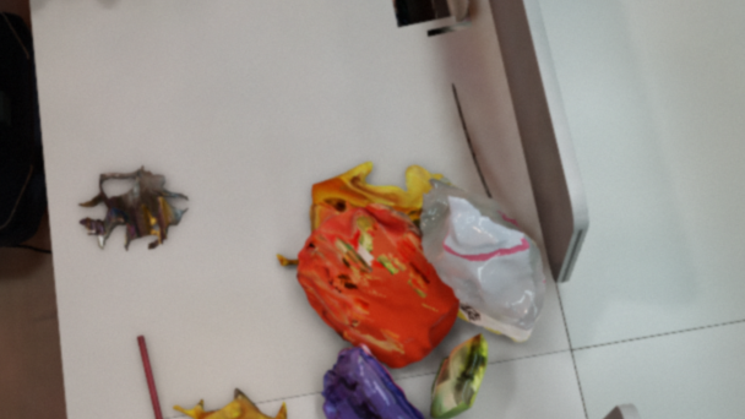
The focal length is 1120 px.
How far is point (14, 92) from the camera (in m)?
2.41
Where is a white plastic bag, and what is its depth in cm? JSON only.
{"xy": [474, 249], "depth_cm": 127.5}
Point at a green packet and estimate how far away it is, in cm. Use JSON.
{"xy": [467, 364], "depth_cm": 138.8}
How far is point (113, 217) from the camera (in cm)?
161.7
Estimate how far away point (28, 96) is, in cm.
240.3
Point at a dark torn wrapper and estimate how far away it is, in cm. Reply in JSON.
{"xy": [145, 208], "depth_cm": 160.9}
